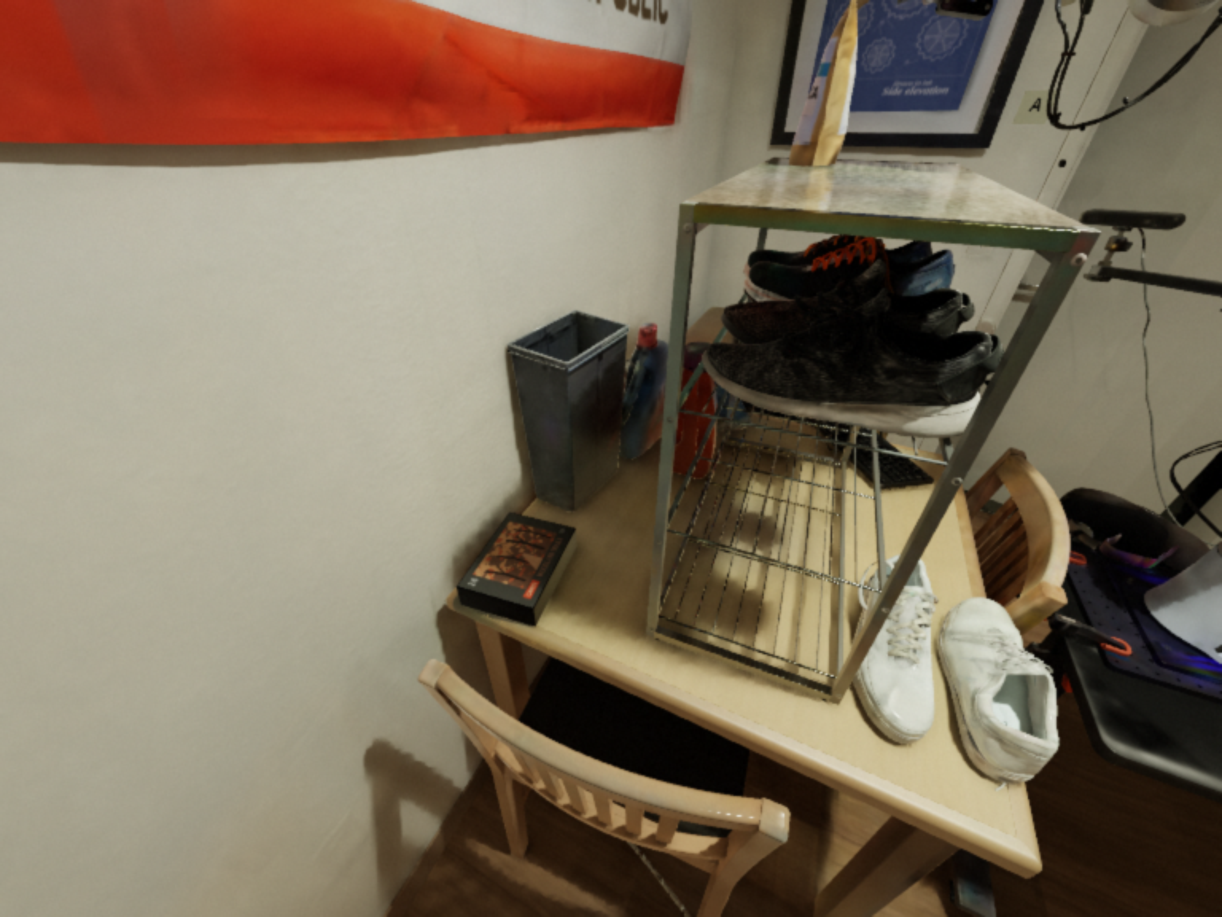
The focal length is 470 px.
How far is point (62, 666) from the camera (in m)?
0.42
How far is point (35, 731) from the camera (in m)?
0.41
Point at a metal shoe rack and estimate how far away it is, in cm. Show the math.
Position in the image: (751, 193)
Edges: (670, 320), (962, 482)
Size in the image = √((962 − 670)² + (482 − 320)²) = 334 px
Real size ≈ 31.8 cm
Depth = focal length × real size ÷ size in the image = 470 × 31.8 ÷ 334 = 44.7 cm
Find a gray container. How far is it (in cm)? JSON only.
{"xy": [591, 351], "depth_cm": 84.2}
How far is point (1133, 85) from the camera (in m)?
1.43
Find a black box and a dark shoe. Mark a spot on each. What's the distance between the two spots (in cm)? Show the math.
Black box: pixel (548, 546), depth ≈ 87.5 cm
Dark shoe: pixel (893, 362), depth ≈ 46.3 cm
Difference in the image plane ≈ 46.8 cm
Depth difference = 87.5 − 46.3 = 41.2 cm
Straight-line distance = √(difference in the image plane² + depth difference²) = √(46.8² + 41.2²) = 62.4 cm
